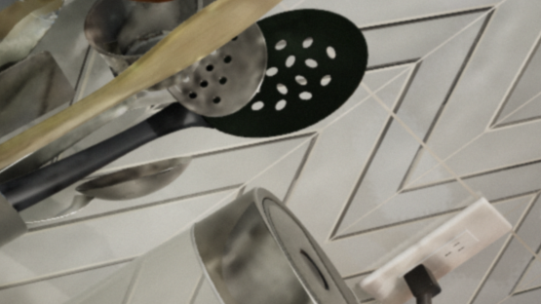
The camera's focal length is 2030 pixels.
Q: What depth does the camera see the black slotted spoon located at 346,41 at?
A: 1.15 metres
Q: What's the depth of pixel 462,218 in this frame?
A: 1.58 metres
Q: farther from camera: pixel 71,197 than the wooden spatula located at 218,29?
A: yes
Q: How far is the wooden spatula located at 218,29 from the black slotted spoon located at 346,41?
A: 0.14 metres
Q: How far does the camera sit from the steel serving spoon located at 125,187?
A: 1.08 metres
